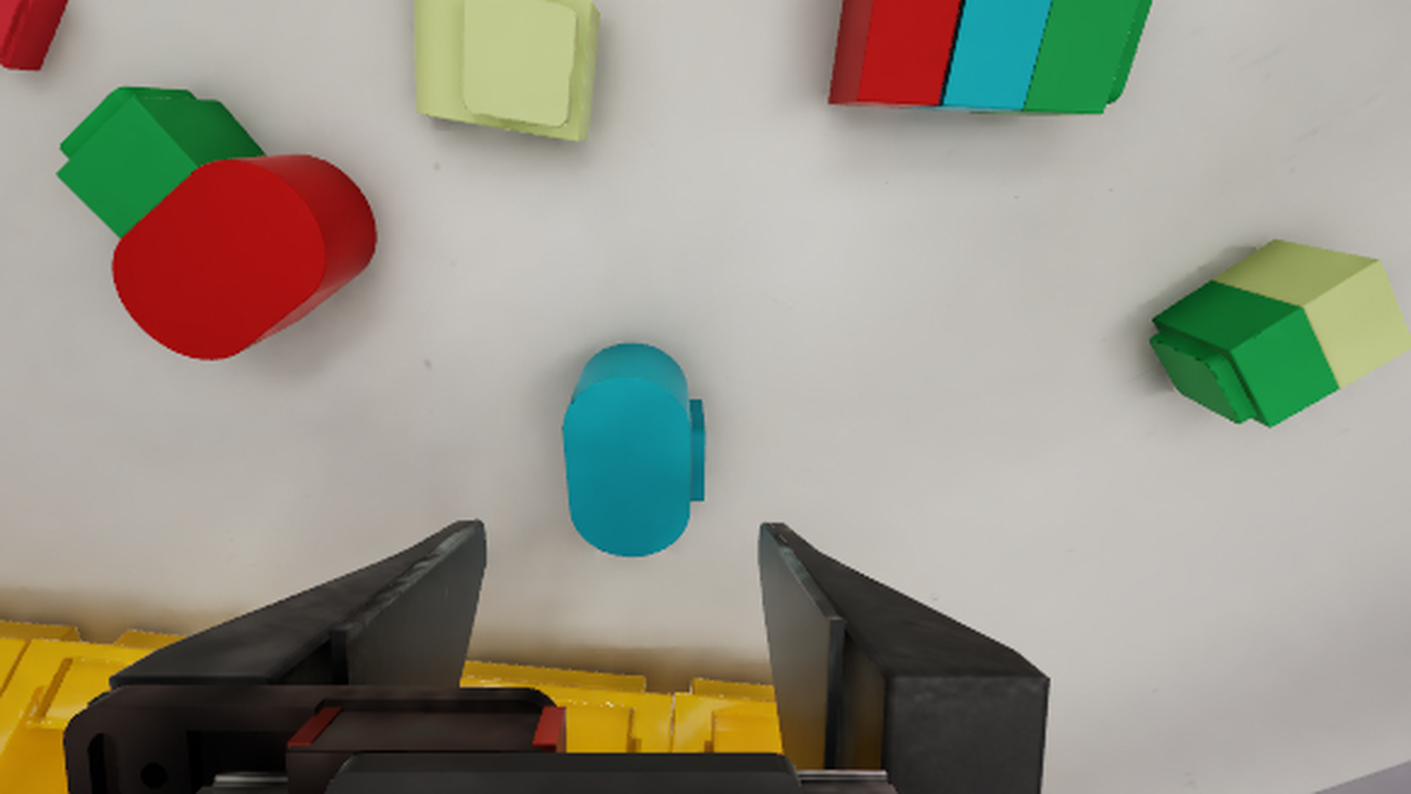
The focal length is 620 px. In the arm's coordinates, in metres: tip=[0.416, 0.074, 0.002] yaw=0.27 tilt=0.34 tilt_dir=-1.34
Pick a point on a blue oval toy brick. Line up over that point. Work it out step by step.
Blue oval toy brick: at (642, 487)
Going straight down, the gripper lands at: (632, 496)
Error right in the picture ≈ 0.003 m
Error up in the picture ≈ 0.003 m
Picture right, in the arm's axes = (cos(yaw), sin(yaw)) = (cos(0.27), sin(0.27)) = (0.964, 0.267)
Picture up, in the arm's axes = (-sin(yaw), cos(yaw)) = (-0.267, 0.964)
Move = error right × picture right + error up × picture up = 0.003 × (0.964, 0.267) + 0.003 × (-0.267, 0.964) = (0.002, 0.004) m
Goal = tip + move = (0.416, 0.074) + (0.002, 0.004) = (0.418, 0.078) m
Distance to move = √(0.002² + 0.004²) = 0.004 m
Lined up before the move (within 0.02 m)? 0.004 < 0.02, so yes
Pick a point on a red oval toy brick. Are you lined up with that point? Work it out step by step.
Red oval toy brick: at (238, 267)
Going straight down, the gripper lands at: (632, 496)
Error right in the picture ≈ -0.104 m
Error up in the picture ≈ 0.071 m
Picture right, in the arm's axes = (cos(yaw), sin(yaw)) = (cos(0.27), sin(0.27)) = (0.964, 0.267)
Picture up, in the arm's axes = (-sin(yaw), cos(yaw)) = (-0.267, 0.964)
Move = error right × picture right + error up × picture up = -0.104 × (0.964, 0.267) + 0.071 × (-0.267, 0.964) = (-0.119, 0.041) m
Goal = tip + move = (0.416, 0.074) + (-0.119, 0.041) = (0.297, 0.115) m
Distance to move = √((-0.119)² + 0.041²) = 0.126 m
Lined up (within 0.02 m)? 0.126 ≥ 0.02, so no
